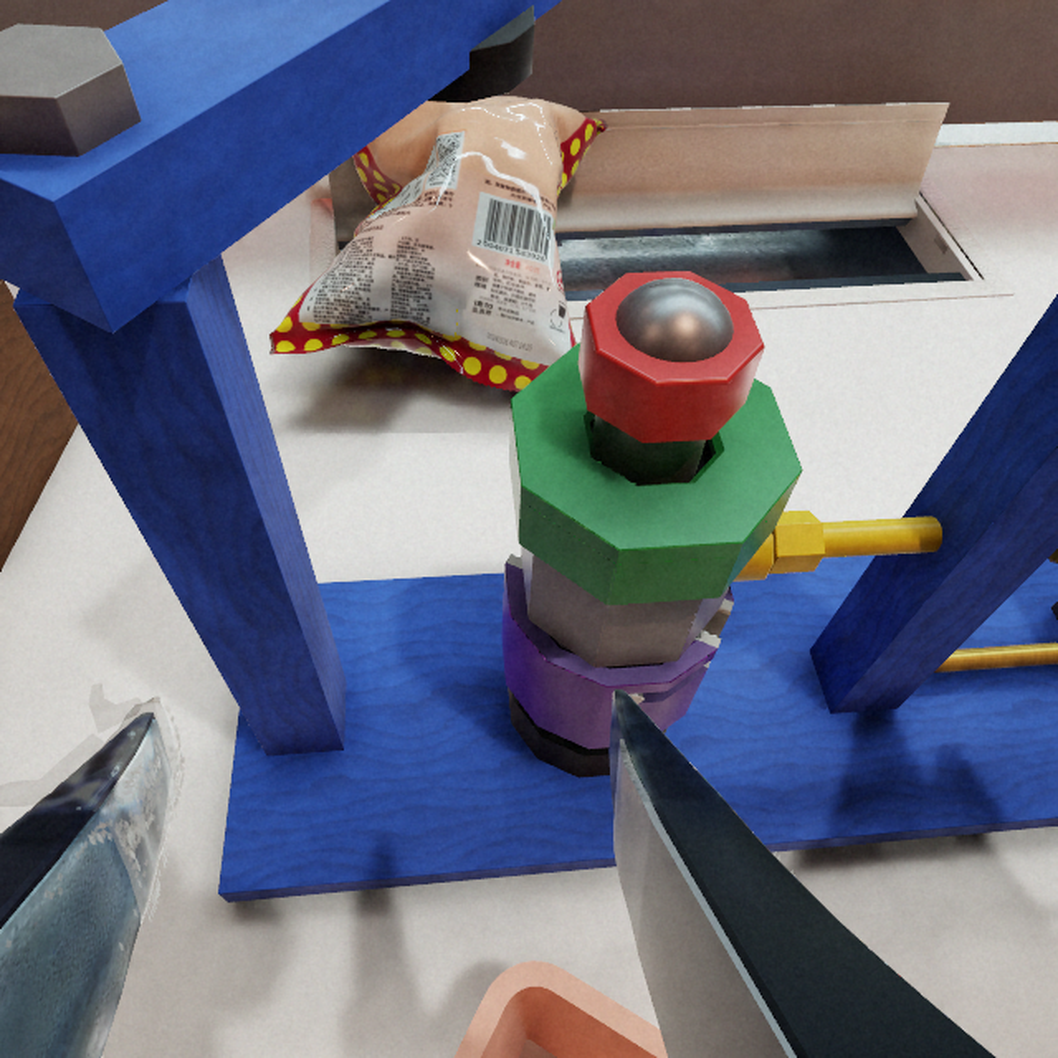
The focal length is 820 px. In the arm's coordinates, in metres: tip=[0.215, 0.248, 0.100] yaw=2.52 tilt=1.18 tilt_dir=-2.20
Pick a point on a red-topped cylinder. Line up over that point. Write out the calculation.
Red-topped cylinder: pixel (662, 412)
Spot straight below the gripper: (441, 965)
Offset right in the image ≈ 0.049 m
Offset up in the image ≈ 0.064 m
Image right, in the arm's axes = (cos(yaw), sin(yaw)) = (cos(2.52), sin(2.52)) = (-0.813, 0.582)
Image up, in the arm's axes = (-sin(yaw), cos(yaw)) = (-0.582, -0.813)
Move = offset right × image right + offset up × image up = 0.049 × (-0.813, 0.582) + 0.064 × (-0.582, -0.813) = (-0.077, -0.024) m
New position = tip + move = (0.215, 0.248) + (-0.077, -0.024) = (0.138, 0.224) m
Distance to move = √((-0.077)² + (-0.024)²) = 0.081 m
Lined up before the move (within 0.02 m)? 0.081 ≥ 0.02, so no
